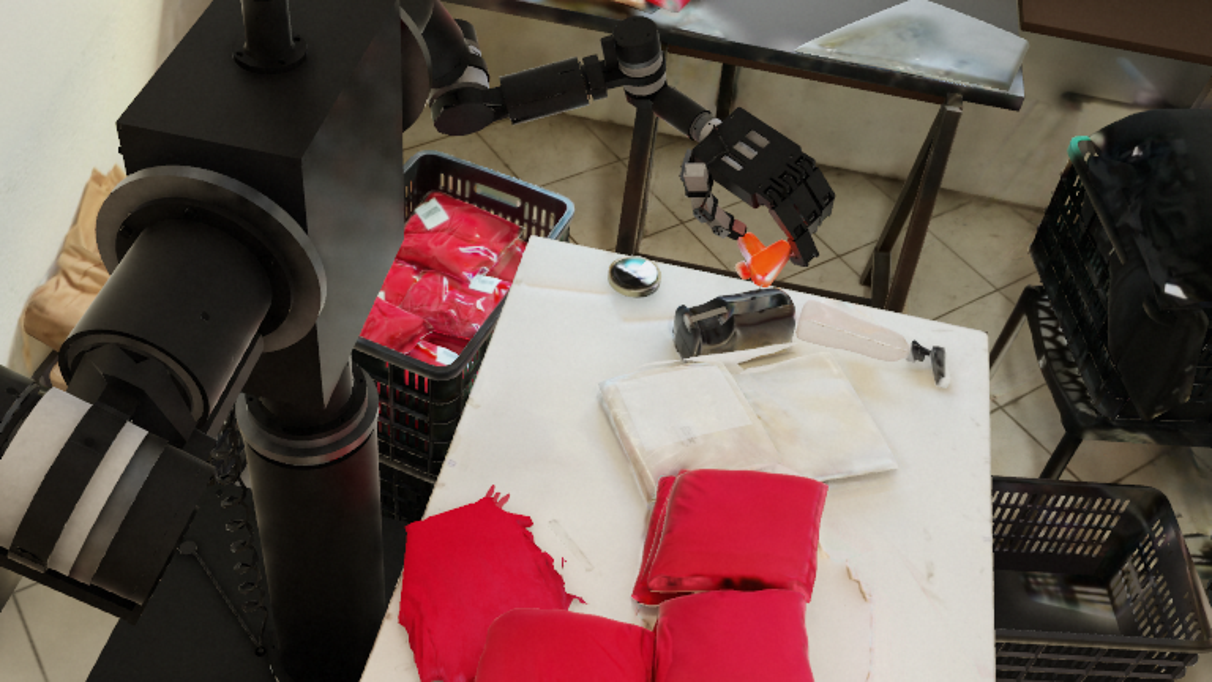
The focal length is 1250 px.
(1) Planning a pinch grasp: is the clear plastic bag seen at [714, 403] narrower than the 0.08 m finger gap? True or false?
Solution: false
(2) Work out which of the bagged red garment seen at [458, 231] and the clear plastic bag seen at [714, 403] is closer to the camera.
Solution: the clear plastic bag
